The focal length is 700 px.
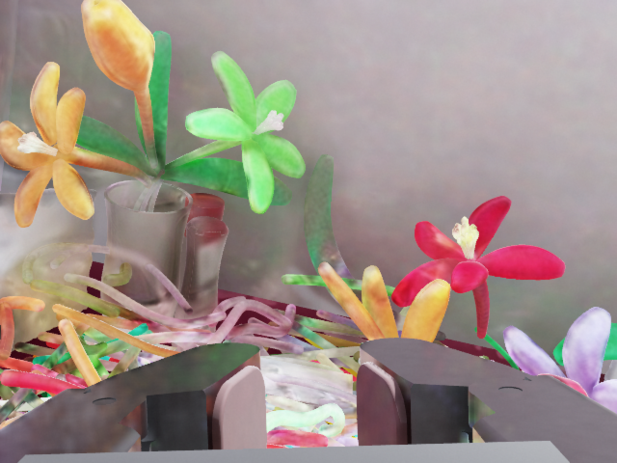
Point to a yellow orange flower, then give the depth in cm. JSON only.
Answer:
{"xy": [382, 321], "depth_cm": 36.8}

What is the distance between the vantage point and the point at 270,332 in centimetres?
42.8

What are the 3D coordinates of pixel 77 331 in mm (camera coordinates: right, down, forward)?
(-123, 53, 375)

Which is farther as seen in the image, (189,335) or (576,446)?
(189,335)

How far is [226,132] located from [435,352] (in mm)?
221

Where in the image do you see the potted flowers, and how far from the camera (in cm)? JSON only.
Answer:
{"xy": [125, 61], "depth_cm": 33.5}

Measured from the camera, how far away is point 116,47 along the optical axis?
328 millimetres

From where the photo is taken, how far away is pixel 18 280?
1.441ft

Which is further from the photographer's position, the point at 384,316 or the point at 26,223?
the point at 26,223

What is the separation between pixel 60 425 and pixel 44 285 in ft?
0.943

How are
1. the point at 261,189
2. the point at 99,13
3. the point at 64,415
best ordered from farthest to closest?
the point at 261,189, the point at 99,13, the point at 64,415

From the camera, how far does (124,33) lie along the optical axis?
0.327 meters

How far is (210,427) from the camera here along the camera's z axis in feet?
0.532

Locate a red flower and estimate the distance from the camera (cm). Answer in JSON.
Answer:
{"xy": [472, 275], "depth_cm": 34.0}

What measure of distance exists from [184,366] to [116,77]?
206 mm

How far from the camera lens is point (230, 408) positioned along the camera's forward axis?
0.167m

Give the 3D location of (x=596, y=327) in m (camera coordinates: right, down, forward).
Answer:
(0.139, 0.046, 0.340)

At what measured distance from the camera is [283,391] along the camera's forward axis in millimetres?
361

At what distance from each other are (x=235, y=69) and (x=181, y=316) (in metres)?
0.170

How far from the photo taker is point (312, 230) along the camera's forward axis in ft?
1.560
